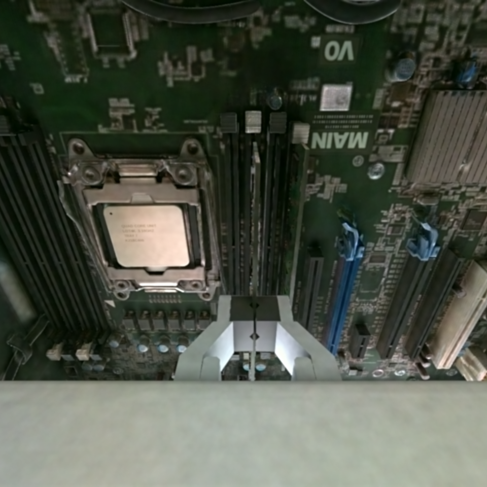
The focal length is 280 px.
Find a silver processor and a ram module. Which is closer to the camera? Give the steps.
Silver processor: pixel (146, 220), depth ≈ 15.1 cm
Ram module: pixel (255, 220), depth ≈ 9.7 cm
Comparison: 9.7 < 15.1
Answer: ram module
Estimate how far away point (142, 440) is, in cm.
6.5
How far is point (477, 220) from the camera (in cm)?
15.8
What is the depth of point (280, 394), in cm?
7.5
